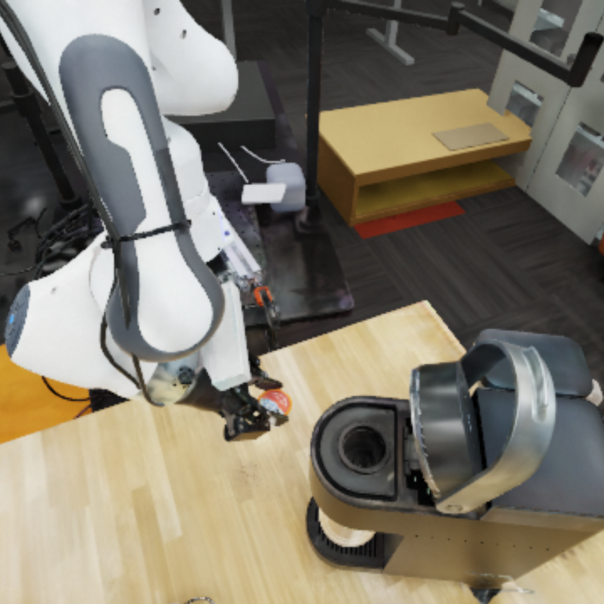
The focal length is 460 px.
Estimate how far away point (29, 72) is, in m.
0.346
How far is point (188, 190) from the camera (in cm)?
79.2
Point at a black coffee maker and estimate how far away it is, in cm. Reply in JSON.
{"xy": [438, 470], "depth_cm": 37.8}
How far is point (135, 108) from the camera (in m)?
0.342
